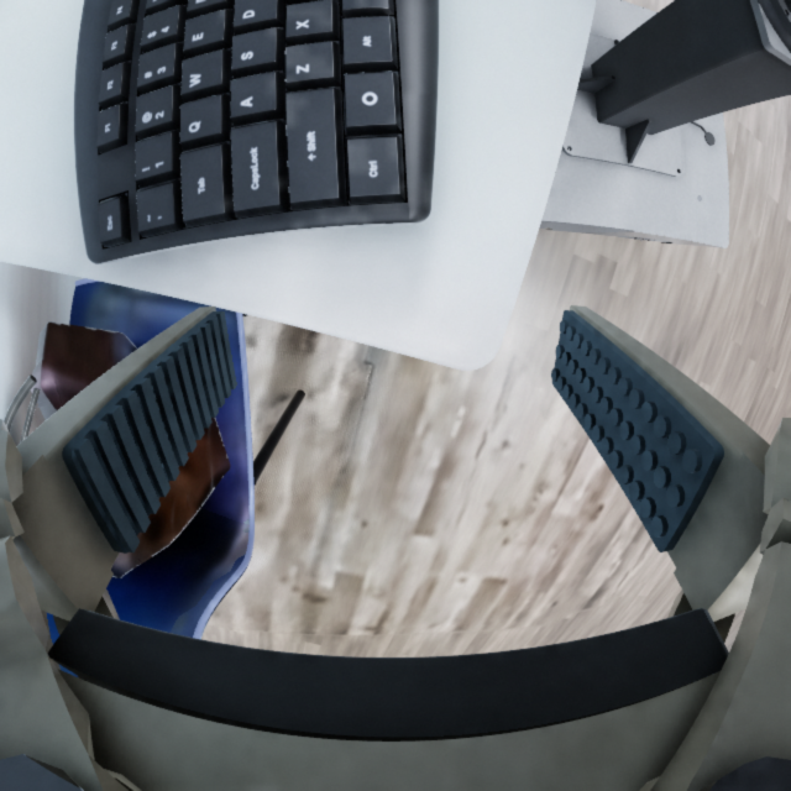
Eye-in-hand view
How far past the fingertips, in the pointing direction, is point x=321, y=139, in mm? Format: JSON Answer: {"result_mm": 38}
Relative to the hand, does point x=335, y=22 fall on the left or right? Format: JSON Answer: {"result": "left"}
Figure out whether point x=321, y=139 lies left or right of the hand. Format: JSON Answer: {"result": "left"}
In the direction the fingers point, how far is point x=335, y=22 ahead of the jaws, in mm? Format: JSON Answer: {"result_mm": 46}
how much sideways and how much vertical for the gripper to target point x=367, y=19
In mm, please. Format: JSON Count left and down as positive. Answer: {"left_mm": 8, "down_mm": -98}
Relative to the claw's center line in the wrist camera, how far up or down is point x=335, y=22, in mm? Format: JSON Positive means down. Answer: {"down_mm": -97}
